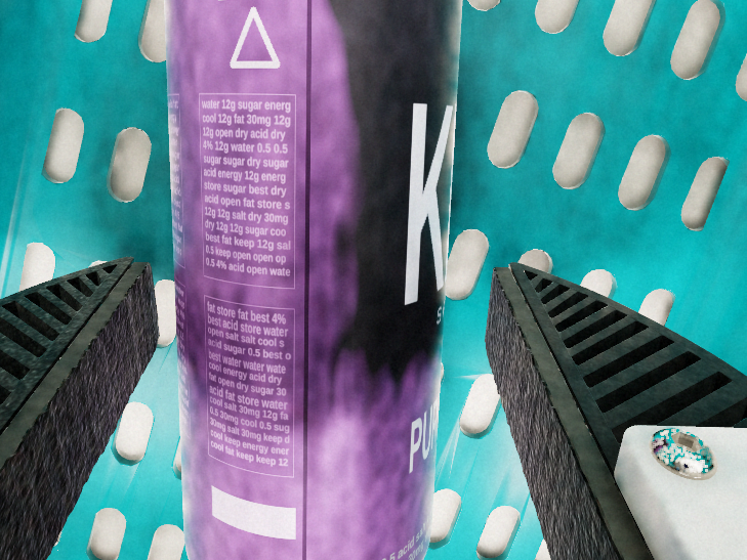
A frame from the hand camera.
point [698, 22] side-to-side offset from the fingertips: right 0.093 m
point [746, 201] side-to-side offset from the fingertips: right 0.107 m
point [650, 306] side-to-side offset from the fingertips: right 0.089 m
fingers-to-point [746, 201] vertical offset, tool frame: up 0.018 m
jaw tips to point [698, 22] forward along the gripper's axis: 0.035 m
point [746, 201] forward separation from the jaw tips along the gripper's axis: 0.020 m
